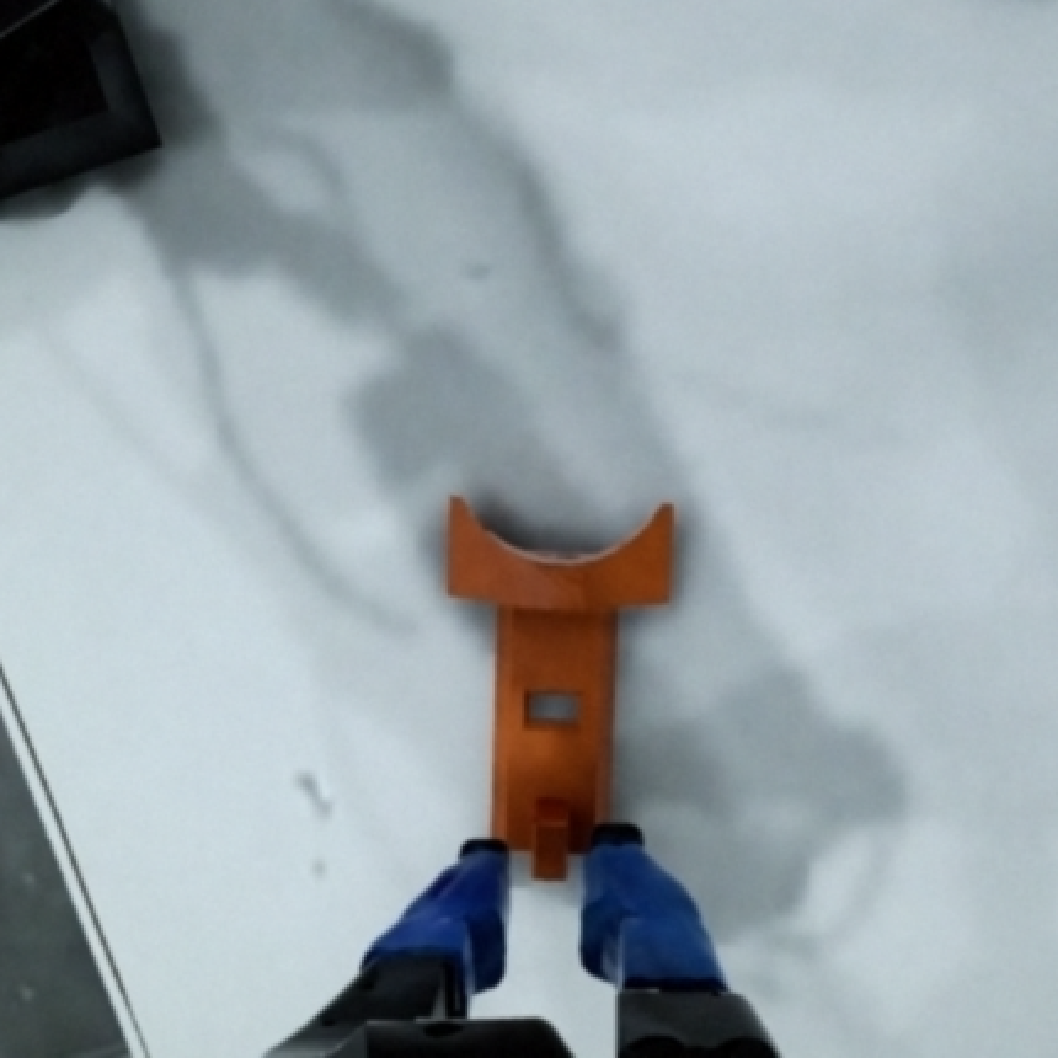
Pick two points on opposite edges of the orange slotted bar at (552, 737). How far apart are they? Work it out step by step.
True size ≈ 7.3 cm
Edge pixels: (548, 880), (559, 553)
Apparent size = sqrt((559 - 548)^2 + (880 - 553)^2) = 327 px
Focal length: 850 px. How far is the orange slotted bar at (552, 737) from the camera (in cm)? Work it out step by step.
Distance = focal length * true size / apparent size = 850 * 7.3 / 327 = 19.0 cm
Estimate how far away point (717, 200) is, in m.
0.198
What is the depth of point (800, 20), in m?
0.195
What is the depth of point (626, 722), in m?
0.206
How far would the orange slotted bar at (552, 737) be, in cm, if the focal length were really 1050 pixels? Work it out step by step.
Distance = focal length * true size / apparent size = 1050 * 7.3 / 327 = 23.4 cm
